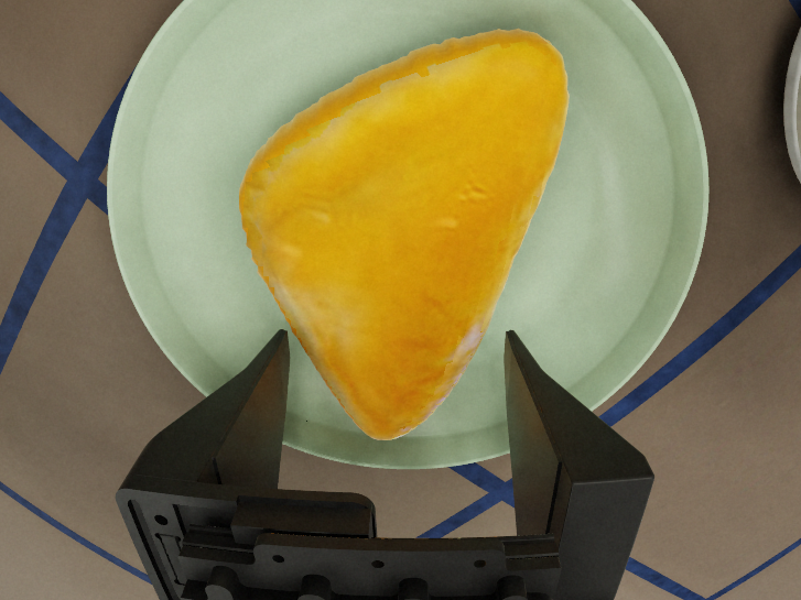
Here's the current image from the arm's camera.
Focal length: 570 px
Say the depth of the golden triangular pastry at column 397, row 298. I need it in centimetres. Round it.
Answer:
17 centimetres.
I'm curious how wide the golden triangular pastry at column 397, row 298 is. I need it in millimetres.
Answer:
Maybe 80 millimetres.
